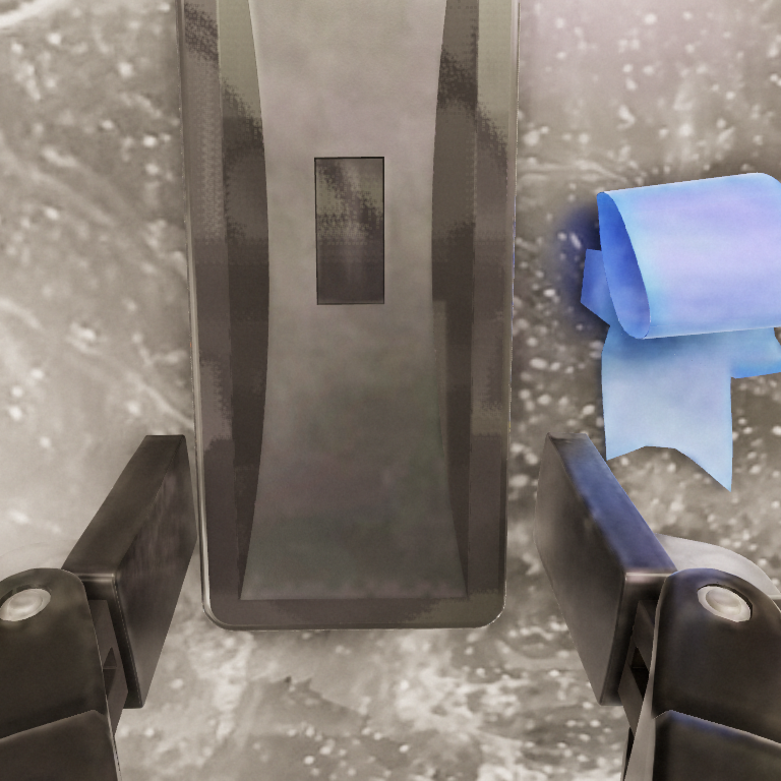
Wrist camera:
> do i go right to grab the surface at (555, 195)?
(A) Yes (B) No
(A)
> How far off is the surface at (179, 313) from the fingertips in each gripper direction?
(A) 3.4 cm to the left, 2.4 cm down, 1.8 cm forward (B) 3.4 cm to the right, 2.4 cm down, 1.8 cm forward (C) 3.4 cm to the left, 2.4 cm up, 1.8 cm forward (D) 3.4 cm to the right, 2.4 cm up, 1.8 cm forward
(C)
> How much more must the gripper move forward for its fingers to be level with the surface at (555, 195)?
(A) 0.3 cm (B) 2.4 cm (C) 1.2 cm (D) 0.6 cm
(B)
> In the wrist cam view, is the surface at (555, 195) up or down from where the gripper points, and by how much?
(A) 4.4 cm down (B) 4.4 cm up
(B)
